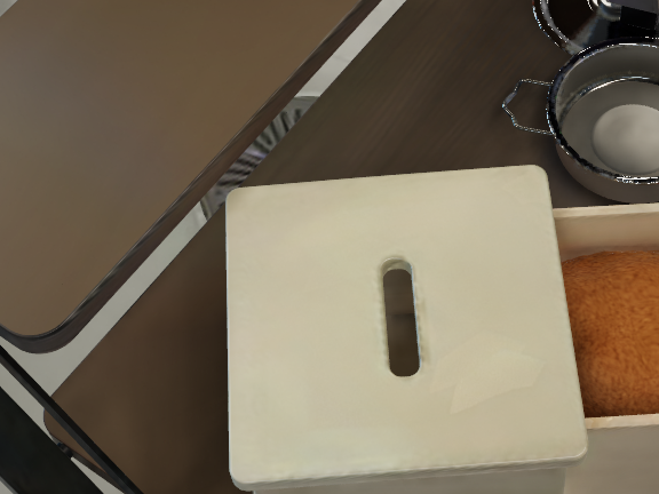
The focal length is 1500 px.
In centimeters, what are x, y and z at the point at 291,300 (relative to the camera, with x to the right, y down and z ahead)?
(-1.7, 2.4, 66.2)

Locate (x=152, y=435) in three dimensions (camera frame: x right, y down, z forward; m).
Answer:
(-0.089, 0.095, 0.756)

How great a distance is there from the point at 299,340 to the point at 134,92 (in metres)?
0.15

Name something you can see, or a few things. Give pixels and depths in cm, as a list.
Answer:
- silver pot (656, 132): 82.7 cm

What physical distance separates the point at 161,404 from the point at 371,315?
159 millimetres

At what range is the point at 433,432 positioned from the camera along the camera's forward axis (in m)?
0.62

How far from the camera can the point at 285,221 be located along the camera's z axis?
685 millimetres

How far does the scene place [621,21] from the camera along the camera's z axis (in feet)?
2.83

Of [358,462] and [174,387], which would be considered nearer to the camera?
[358,462]

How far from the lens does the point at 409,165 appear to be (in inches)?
32.69

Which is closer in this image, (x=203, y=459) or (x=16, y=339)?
(x=16, y=339)

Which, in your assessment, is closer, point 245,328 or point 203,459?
point 245,328

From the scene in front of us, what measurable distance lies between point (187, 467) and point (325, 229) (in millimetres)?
151

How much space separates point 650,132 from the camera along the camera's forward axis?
0.83 m

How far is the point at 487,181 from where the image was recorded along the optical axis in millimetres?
688

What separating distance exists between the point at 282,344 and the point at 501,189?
4.97 inches

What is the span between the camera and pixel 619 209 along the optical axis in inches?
27.27

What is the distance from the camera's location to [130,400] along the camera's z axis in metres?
0.77
